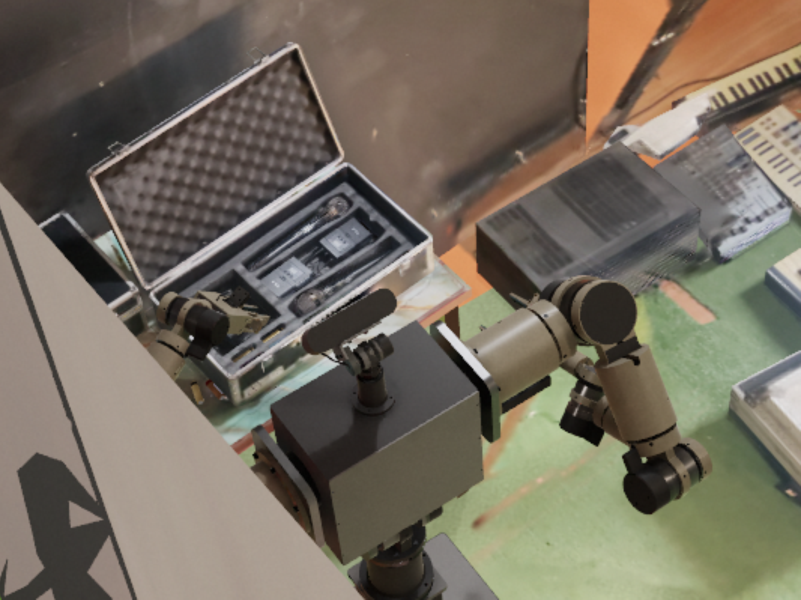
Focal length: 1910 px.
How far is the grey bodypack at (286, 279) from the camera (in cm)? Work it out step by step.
True size ≈ 8.5 cm
Edges: (271, 290), (305, 266)
Size in the image = √((305 - 271)² + (290 - 266)²) = 42 px
Distance from the camera = focal length × true size / size in the image = 1910 × 8.5 / 42 = 386.5 cm
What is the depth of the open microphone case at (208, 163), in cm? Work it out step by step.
True size ≈ 50.8 cm
Edges: (111, 228), (318, 90)
Size in the image = √((318 - 111)² + (228 - 90)²) = 249 px
Distance from the camera = focal length × true size / size in the image = 1910 × 50.8 / 249 = 389.7 cm
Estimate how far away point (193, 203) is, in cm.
372.1
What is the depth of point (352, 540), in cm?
310.4
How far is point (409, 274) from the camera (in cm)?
375.5
